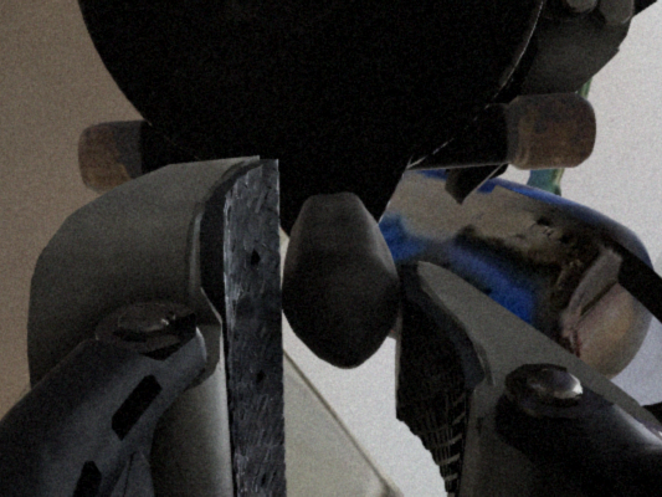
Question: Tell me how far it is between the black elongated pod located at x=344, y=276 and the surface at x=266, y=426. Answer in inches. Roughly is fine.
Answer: Just about 1 in.

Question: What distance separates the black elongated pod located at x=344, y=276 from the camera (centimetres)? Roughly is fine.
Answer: I'd estimate 10 cm.

